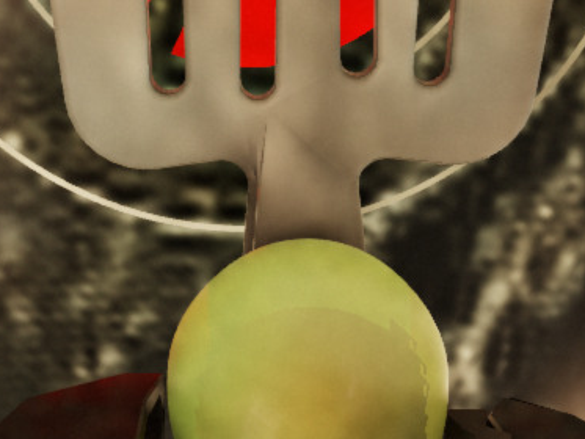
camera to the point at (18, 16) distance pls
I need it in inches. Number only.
4.5
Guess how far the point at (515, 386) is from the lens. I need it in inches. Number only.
5.2
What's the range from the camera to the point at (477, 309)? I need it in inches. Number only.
5.0
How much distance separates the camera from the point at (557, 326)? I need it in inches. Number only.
5.1
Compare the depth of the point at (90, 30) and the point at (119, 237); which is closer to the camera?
point at (90, 30)
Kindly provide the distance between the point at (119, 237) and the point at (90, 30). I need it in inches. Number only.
2.2
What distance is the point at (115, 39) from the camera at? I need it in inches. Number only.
2.7
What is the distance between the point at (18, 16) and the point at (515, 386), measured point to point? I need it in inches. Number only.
3.1
